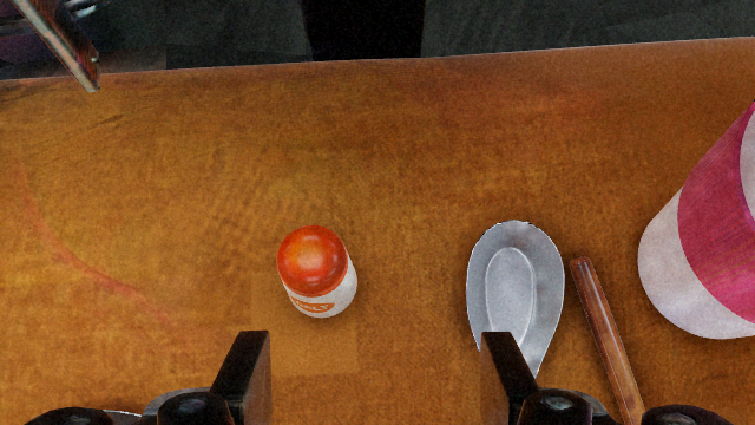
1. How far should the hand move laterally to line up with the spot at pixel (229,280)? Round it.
left: 3 inches
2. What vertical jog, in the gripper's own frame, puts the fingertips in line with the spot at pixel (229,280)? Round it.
down: 1 inch
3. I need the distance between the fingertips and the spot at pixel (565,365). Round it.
7 inches
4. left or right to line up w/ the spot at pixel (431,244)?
right
